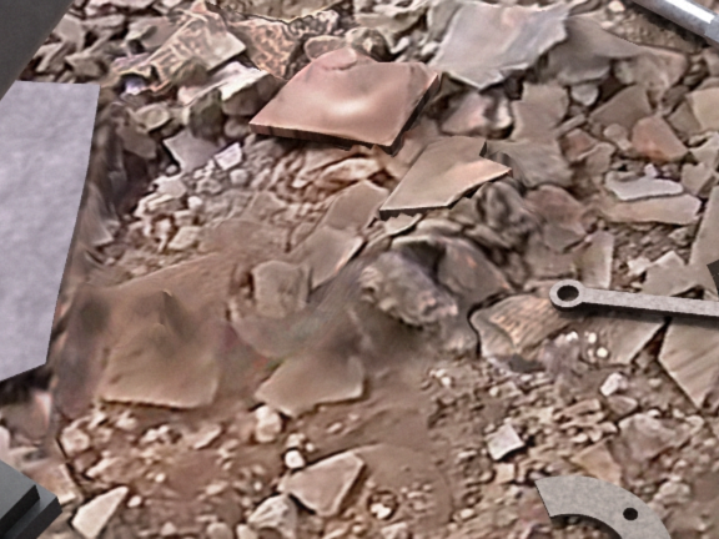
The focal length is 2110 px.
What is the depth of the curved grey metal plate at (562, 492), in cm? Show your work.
Physical size: about 6.1 cm
Edge pixels: (535, 487), (664, 524)
Size in the image = sqrt((664 - 535)^2 + (524 - 487)^2) = 134 px
Depth = focal length * physical size / size in the image = 2110 * 6.1 / 134 = 96.1 cm
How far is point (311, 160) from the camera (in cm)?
112.5
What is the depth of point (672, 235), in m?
1.068
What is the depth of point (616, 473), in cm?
98.8
